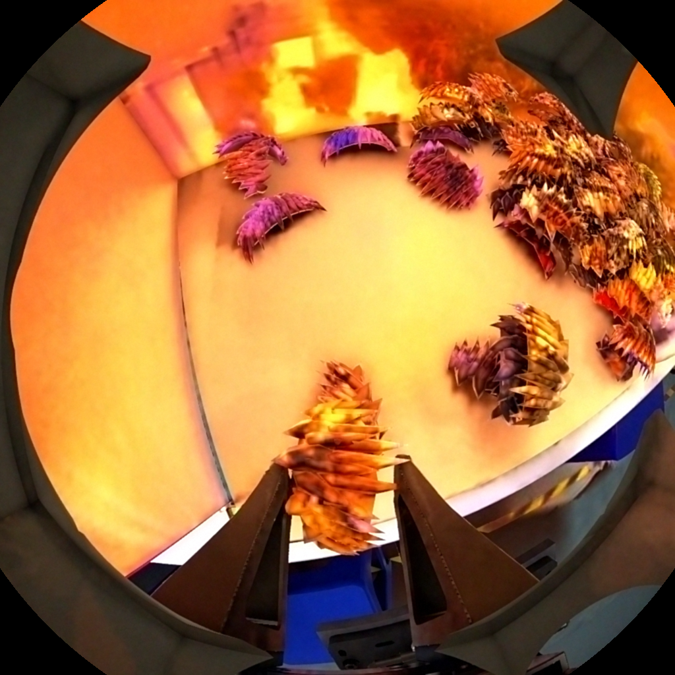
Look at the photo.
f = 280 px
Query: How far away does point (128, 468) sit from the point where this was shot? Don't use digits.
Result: Ninety-five millimetres.
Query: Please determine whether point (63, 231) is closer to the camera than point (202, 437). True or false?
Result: True.
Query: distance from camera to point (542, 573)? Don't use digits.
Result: One hundred twenty-seven millimetres.
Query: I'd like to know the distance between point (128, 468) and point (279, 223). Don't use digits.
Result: One hundred sixty-six millimetres.
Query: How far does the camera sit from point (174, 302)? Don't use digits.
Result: One hundred eighty-five millimetres.
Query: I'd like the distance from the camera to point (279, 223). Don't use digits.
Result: One hundred seventy-three millimetres.
